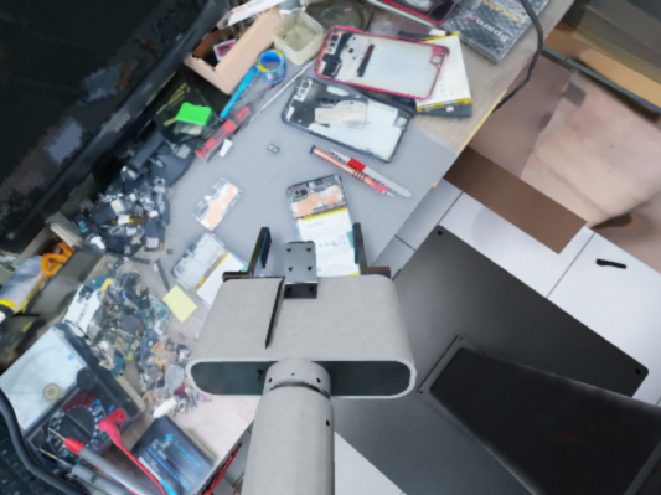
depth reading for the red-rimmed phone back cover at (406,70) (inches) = 18.2
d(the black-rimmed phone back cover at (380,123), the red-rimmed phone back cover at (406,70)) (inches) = 3.0
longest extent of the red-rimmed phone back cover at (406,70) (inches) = 6.3
